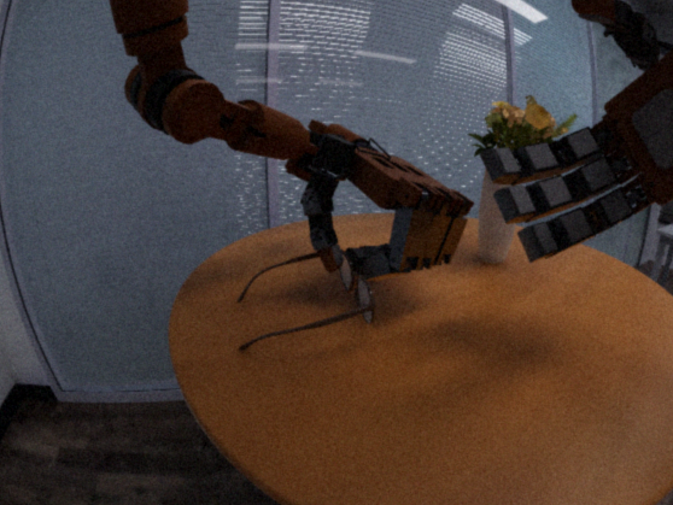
<question>Check whether the distance from the camera to the flower bouquet @ (x=537, y=123) exceeds 90 cm. True or false?</question>
<answer>False</answer>
<question>Check whether the distance from the camera to the glasses @ (x=363, y=293) exceeds 10 cm. True or false?</question>
<answer>True</answer>
<question>Check whether the distance from the camera to the point at (x=497, y=235) exceeds 27 cm. True or false?</question>
<answer>True</answer>
<question>Check whether the distance from the camera to the point at (x=233, y=381) exceeds 20 cm. True or false?</question>
<answer>True</answer>
